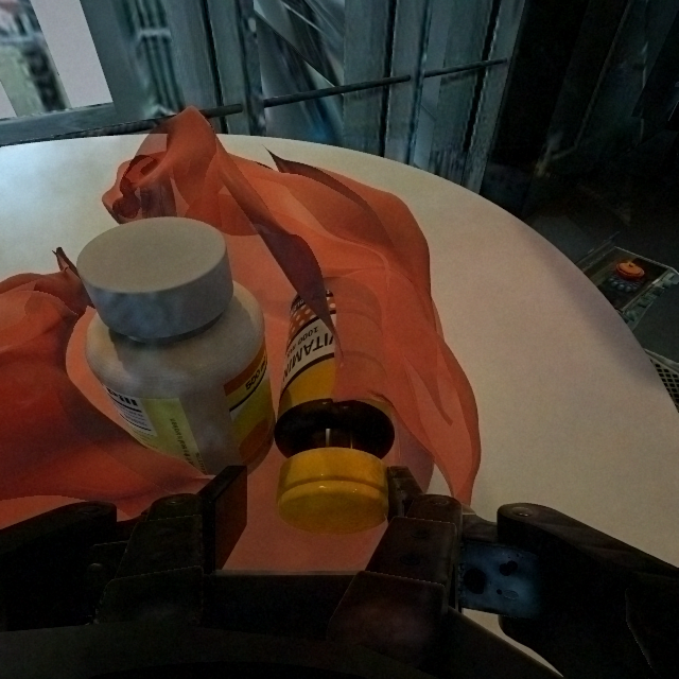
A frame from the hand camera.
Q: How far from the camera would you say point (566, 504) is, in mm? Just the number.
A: 174
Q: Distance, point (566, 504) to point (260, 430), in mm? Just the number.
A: 136
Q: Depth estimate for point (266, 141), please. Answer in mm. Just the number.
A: 604
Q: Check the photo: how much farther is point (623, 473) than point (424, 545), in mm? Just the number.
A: 120
